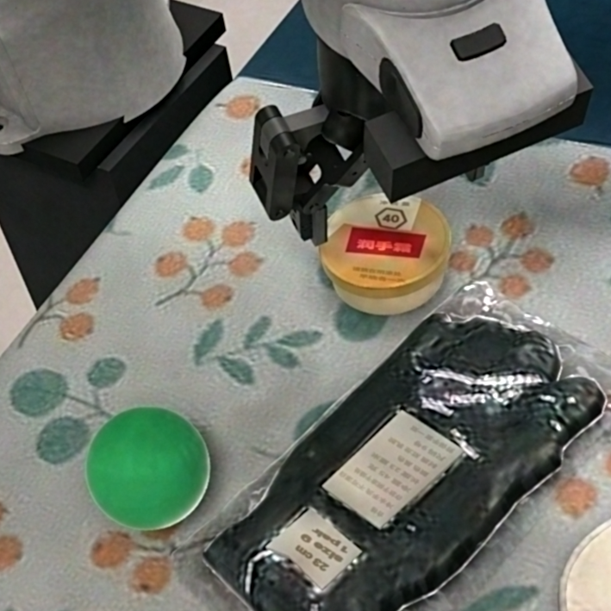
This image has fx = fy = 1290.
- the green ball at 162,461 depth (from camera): 24 inches.
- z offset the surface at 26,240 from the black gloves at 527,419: 13 inches.
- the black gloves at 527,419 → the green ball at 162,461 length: 7 inches.
